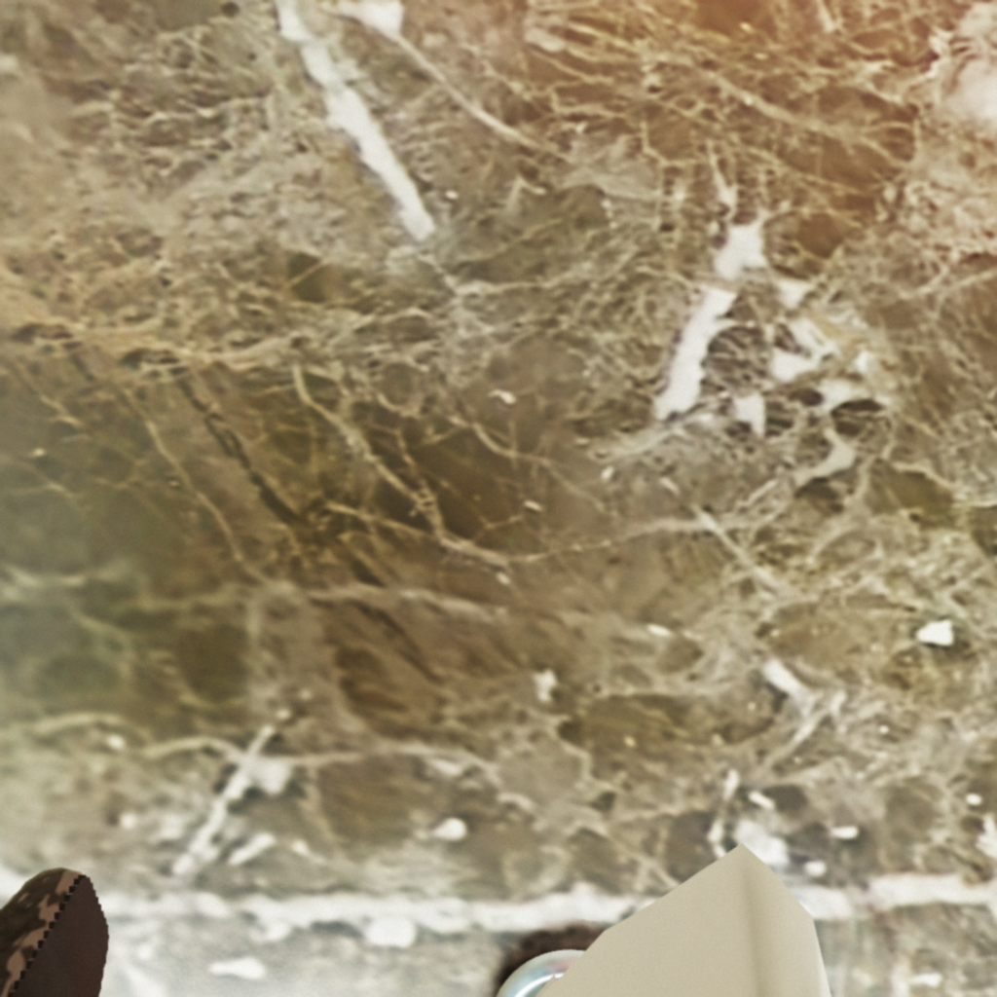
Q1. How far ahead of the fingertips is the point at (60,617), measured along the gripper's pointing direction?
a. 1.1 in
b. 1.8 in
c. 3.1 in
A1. c.

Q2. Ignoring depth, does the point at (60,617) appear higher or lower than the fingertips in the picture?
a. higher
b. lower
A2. a.

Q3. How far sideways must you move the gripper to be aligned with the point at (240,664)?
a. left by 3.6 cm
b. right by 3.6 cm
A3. a.

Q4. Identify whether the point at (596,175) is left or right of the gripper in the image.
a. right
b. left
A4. a.

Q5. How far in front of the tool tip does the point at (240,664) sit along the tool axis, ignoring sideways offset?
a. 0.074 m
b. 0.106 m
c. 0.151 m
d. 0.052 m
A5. a.

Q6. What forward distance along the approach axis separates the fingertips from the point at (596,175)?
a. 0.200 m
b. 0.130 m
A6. b.

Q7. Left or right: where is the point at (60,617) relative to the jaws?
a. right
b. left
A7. b.

